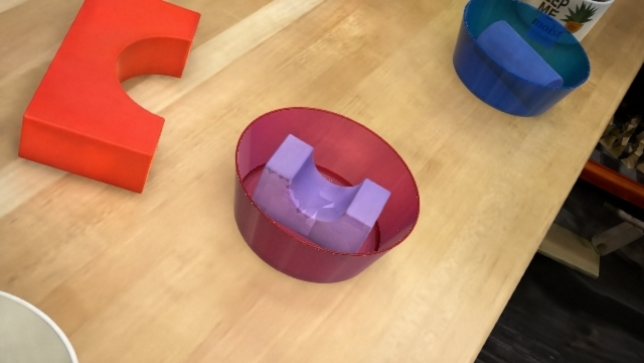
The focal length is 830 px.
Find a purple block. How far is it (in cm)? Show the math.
Position in the image: (315, 208)
Edge pixels: (264, 166), (371, 228)
Size in the image = sqrt((371 - 264)^2 + (228 - 166)^2) = 124 px
Actual size: about 7.5 cm
Distance = focal length * actual size / size in the image = 830 * 7.5 / 124 = 50.2 cm
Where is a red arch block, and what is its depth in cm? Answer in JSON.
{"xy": [129, 44], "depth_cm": 53.8}
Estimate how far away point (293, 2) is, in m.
0.701
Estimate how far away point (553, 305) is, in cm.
178.7
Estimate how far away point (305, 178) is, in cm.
52.1
